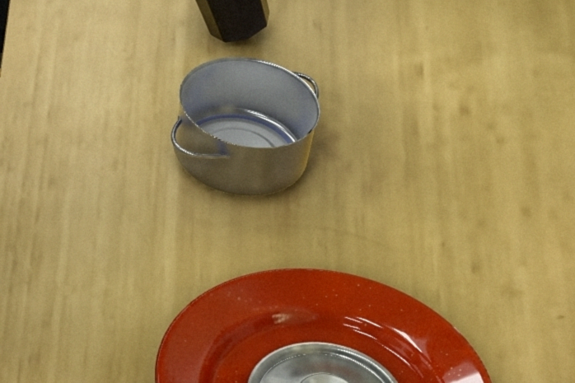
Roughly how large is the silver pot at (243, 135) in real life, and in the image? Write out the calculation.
Real size ~ 11.2 cm
Opposite edges: (177, 113), (312, 140)
Size in the image = sqrt((312 - 177)**2 + (140 - 113)**2) = 138 px
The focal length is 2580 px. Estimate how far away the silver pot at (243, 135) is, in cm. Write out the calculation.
Depth = focal length * real size / size in the image = 2580 * 11.2 / 138 = 209.4 cm
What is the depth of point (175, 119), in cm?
216.3
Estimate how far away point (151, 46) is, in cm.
223.3
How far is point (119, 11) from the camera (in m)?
2.26
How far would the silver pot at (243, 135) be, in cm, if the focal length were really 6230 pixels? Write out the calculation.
Depth = focal length * real size / size in the image = 6230 * 11.2 / 138 = 505.6 cm
